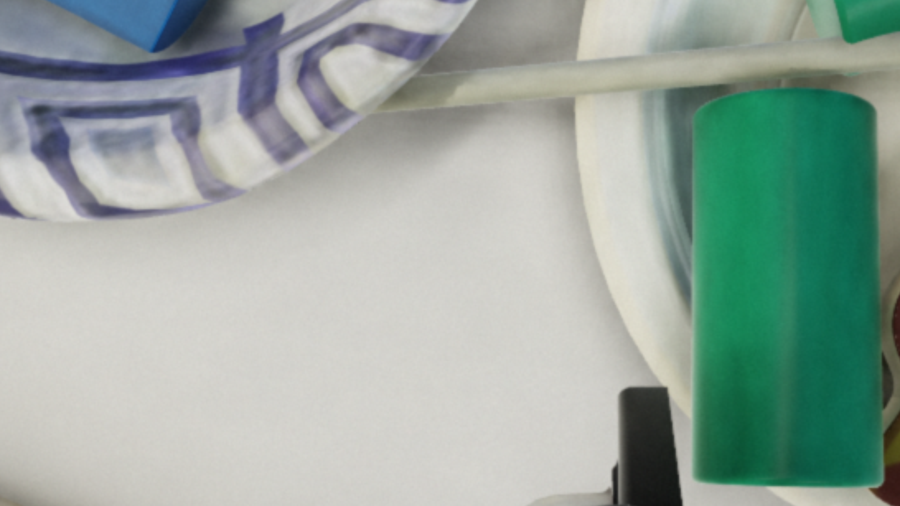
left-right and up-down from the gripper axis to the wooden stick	left by 2.9 cm; up by 4.4 cm
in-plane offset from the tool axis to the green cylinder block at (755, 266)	left by 1.0 cm; up by 1.8 cm
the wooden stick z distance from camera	19.5 cm
